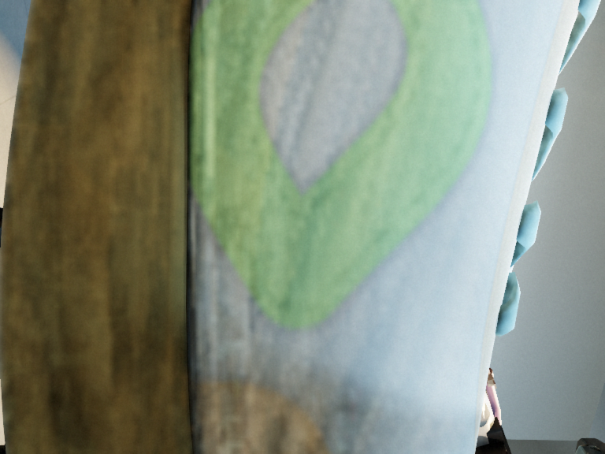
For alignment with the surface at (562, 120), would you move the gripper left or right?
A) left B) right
B
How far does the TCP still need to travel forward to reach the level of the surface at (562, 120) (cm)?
1.3 cm
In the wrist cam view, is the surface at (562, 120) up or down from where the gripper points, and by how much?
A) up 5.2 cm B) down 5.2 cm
A
